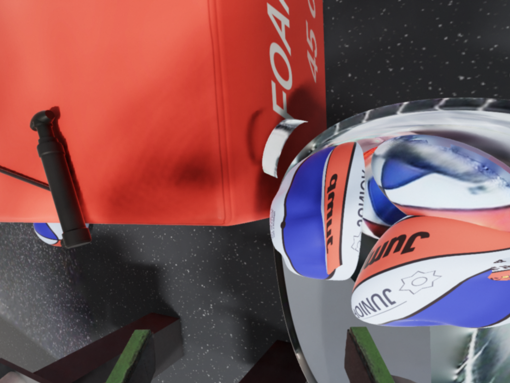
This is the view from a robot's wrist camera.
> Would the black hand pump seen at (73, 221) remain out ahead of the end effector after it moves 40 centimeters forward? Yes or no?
No.
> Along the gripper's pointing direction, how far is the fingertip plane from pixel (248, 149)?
27.7 centimeters.
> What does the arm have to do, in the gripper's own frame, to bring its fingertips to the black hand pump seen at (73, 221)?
Left by 27.3 centimeters, down by 4.4 centimeters, forward by 31.8 centimeters.
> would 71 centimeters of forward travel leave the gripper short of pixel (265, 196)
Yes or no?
No.
